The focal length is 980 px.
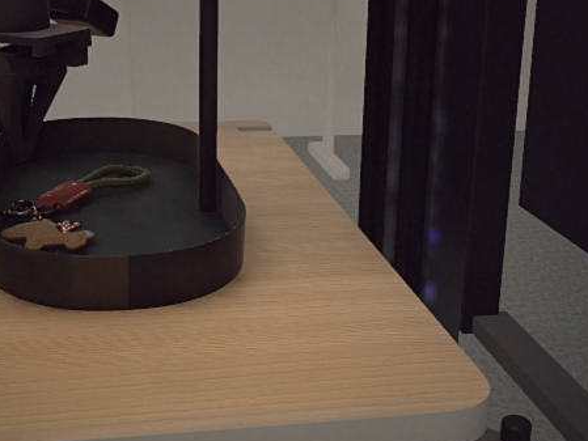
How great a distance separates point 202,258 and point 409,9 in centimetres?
65.3

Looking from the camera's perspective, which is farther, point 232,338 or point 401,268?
point 401,268

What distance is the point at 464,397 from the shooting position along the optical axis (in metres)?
0.440

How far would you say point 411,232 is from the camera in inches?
45.44

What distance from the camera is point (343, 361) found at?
47.1cm

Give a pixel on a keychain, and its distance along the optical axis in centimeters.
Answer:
(45, 237), 59.3 centimeters

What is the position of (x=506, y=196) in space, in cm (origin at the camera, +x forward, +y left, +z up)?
(204.9, -44.0, 4.9)

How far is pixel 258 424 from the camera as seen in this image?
41.2 cm

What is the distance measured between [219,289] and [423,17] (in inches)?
24.21

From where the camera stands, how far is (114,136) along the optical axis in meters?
0.785

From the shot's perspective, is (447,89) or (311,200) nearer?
(311,200)

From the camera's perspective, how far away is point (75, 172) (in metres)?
0.738

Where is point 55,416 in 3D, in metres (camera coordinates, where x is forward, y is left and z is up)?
(0.413, 0.101, -0.083)

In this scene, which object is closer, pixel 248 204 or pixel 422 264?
pixel 248 204

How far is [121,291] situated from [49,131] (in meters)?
0.288

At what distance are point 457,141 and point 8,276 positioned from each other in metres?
0.734

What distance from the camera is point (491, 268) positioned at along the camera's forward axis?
209.4cm

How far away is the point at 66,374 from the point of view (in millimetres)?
450
